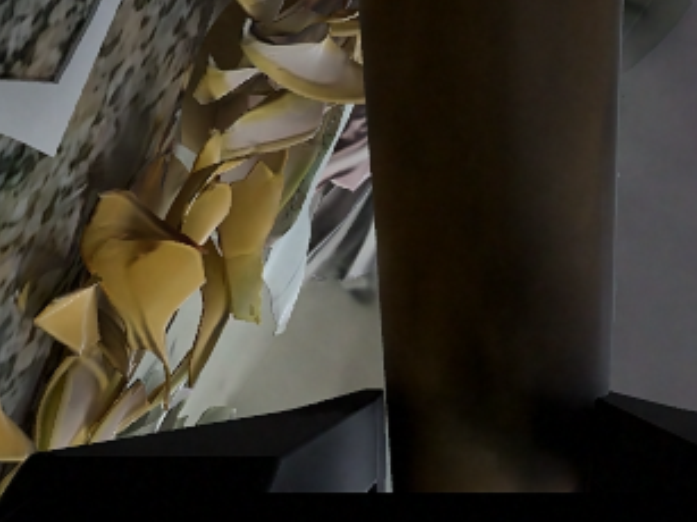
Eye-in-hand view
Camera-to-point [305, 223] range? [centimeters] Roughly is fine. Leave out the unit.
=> 70
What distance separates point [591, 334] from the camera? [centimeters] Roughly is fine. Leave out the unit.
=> 14
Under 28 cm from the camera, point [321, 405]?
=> yes
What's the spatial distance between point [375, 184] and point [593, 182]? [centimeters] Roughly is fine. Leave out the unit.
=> 2
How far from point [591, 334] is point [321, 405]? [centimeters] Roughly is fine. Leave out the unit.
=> 3
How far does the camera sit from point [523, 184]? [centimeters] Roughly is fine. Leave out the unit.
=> 12
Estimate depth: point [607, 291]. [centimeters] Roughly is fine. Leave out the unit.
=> 14
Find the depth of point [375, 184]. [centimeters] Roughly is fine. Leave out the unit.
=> 13
